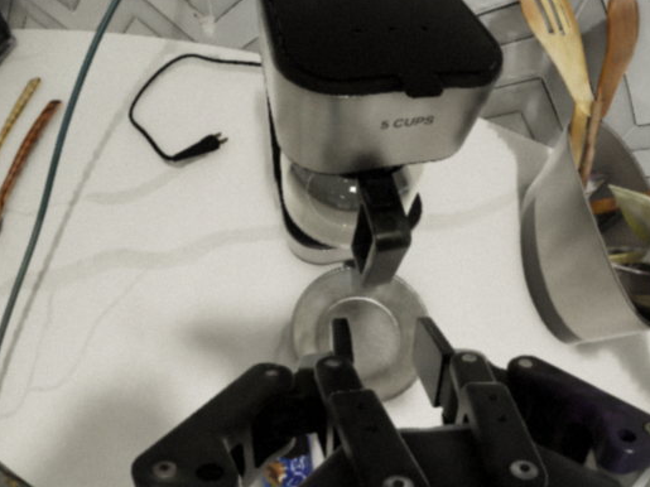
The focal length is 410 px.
1. How far off is the coffee maker at pixel column 302, row 18 from the hand's fingertips? Tell me briefly.
17.8 cm.
2. How much left-right adjustment before the fingers are lined up with the spot at pixel column 258, row 321? Tell me briefly.
8.2 cm to the left, approximately.
3. Exercise: find the lateral displacement from the fingertips to the spot at pixel column 109, row 343. Tell me briefly.
24.1 cm to the left.
4. The spot at pixel column 109, row 343: still ahead of the fingertips after they advance 10 cm in the direction they face?
Yes
5. Quick check: fingertips to the spot at pixel column 258, row 321, along the approach axis, how far? Tell me briefly.
21.7 cm.
